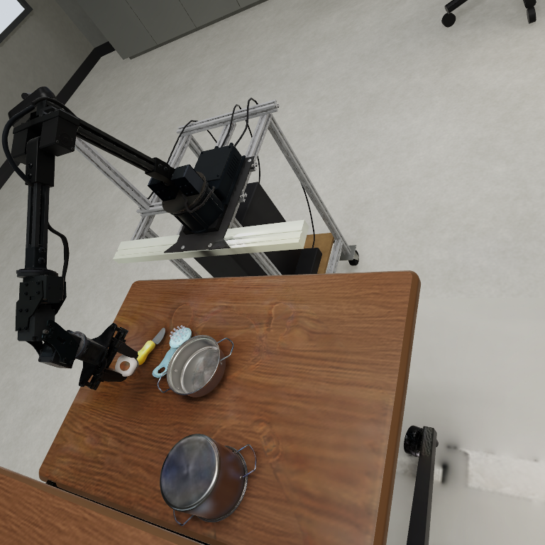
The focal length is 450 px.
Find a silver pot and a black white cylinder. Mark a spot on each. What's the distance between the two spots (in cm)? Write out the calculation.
Silver pot: pixel (201, 356), depth ≈ 74.7 cm
Black white cylinder: pixel (126, 367), depth ≈ 70.2 cm
Gap across the image ≈ 11.2 cm
Depth gap = 74.7 - 70.2 = 4.5 cm
Total distance = sqrt(gap across the image^2 + depth gap^2) = sqrt(11.2^2 + 4.5^2) = 12.1 cm
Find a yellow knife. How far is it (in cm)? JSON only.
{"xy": [142, 353], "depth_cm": 79.9}
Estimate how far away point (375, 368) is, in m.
0.590
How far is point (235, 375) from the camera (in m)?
0.693
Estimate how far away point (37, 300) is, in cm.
56.1
